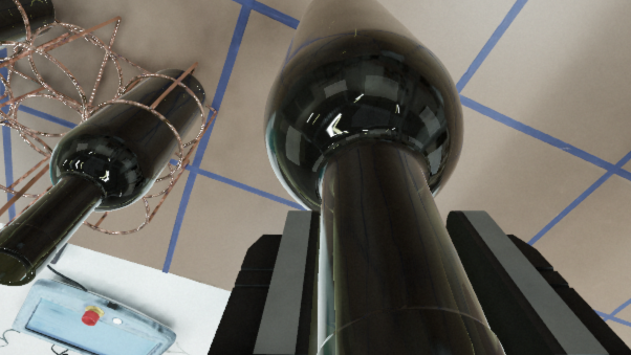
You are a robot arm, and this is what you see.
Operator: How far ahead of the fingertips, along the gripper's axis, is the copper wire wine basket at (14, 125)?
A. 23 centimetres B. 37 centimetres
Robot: A. 23 centimetres
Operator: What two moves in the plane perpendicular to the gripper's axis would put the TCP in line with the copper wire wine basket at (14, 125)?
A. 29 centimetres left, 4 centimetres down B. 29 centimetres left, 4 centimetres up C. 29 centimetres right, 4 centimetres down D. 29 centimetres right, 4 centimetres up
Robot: A. 29 centimetres left, 4 centimetres down
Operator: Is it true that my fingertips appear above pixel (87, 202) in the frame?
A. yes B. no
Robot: B. no
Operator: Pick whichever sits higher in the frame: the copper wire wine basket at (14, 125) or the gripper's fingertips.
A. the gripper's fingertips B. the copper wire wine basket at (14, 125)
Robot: B. the copper wire wine basket at (14, 125)
